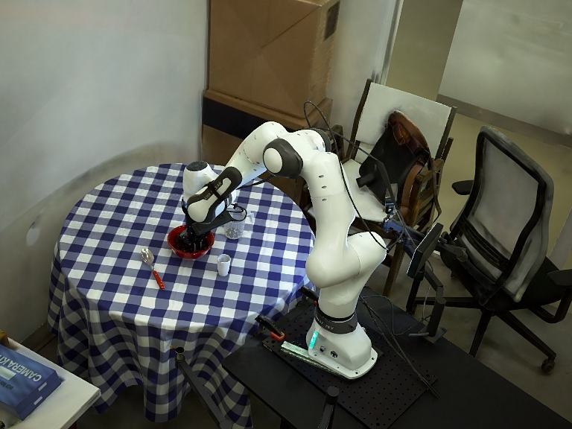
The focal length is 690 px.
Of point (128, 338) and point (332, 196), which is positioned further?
point (128, 338)

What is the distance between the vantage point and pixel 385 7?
3151 millimetres

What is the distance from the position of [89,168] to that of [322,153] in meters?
1.339

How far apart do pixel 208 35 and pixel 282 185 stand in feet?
2.604

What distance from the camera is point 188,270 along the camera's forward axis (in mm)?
2365

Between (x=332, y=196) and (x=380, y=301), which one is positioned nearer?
(x=332, y=196)

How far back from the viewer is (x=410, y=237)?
2.251m

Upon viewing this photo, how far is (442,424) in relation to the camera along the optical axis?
77.37 inches

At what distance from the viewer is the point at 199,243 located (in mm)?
2389

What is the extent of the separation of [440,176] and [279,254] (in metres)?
1.030

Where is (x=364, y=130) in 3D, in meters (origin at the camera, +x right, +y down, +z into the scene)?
(0.381, -0.406, 3.353)

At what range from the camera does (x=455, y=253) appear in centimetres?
222.8

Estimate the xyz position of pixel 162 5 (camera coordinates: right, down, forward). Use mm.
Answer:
(-508, -861, 2855)

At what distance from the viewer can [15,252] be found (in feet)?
8.617

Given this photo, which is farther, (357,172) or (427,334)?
(357,172)

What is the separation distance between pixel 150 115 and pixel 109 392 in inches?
49.22

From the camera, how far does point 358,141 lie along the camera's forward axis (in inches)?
134.57
